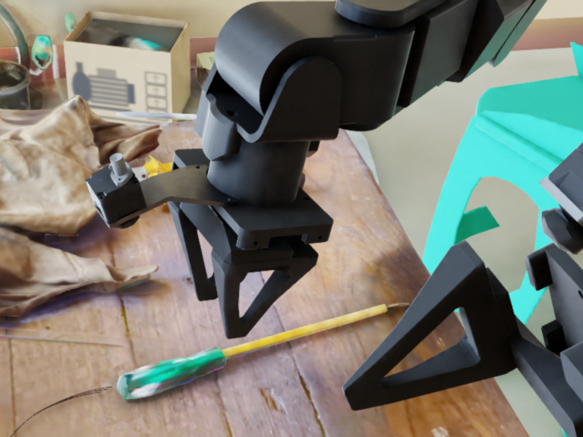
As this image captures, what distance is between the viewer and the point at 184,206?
633 millimetres

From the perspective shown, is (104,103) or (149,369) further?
(104,103)

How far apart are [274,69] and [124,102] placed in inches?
81.53

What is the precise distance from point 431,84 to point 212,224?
0.182m

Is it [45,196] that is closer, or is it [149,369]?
[149,369]

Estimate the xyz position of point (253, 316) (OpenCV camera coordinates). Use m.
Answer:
(-0.024, 0.063, 0.649)

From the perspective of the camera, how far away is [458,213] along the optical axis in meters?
1.822

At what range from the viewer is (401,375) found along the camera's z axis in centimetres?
42.5

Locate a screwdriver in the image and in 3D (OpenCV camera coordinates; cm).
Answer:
(130, 381), at (-10.6, 10.7, 66.0)

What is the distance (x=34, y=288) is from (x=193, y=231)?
6.51 inches

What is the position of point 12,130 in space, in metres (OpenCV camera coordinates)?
(-0.238, -0.075, 0.859)

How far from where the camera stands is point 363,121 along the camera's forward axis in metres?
0.607

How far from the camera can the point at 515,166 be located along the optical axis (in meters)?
1.704

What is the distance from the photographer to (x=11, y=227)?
2.537 ft

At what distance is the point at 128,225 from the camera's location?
58.5 cm

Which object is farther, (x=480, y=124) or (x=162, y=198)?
(x=480, y=124)

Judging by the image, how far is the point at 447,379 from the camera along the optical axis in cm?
43.1

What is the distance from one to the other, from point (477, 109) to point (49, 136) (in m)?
1.072
